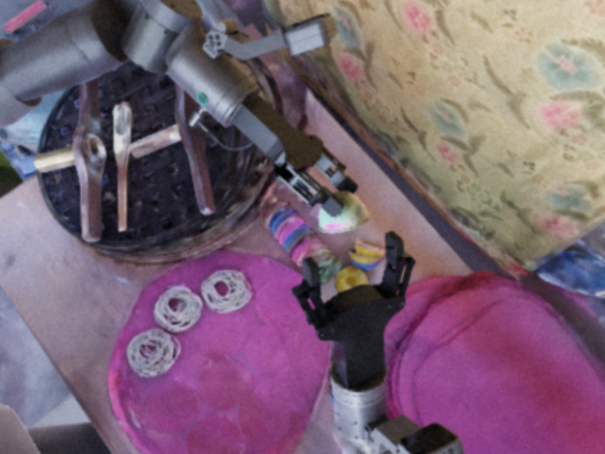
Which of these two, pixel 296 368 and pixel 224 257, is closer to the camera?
pixel 296 368

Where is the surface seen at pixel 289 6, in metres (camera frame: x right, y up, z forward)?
(-0.021, 0.390, 0.979)

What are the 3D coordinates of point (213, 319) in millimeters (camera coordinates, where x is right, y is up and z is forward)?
(-150, -158, 941)

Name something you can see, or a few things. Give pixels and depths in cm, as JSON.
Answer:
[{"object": "pink disc", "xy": [233, 425], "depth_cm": 88.8}, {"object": "small green container", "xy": [344, 219], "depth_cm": 58.1}, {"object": "woven tray", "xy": [266, 167], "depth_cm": 91.5}]

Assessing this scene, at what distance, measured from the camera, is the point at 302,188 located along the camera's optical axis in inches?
22.56

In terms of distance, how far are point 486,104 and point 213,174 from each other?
44.2 centimetres

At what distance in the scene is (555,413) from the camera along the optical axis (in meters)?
0.85

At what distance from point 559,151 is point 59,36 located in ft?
1.97

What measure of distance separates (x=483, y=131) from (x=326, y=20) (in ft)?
1.23

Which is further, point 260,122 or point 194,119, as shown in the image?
point 194,119

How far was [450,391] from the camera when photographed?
0.86 metres

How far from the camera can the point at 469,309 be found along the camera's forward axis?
906 millimetres

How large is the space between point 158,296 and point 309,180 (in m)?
0.49

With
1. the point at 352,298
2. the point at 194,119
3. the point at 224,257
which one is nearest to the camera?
the point at 352,298

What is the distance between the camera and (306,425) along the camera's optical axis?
882mm

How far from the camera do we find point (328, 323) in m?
0.47

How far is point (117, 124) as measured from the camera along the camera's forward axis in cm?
97.3

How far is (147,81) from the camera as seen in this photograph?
0.99 meters
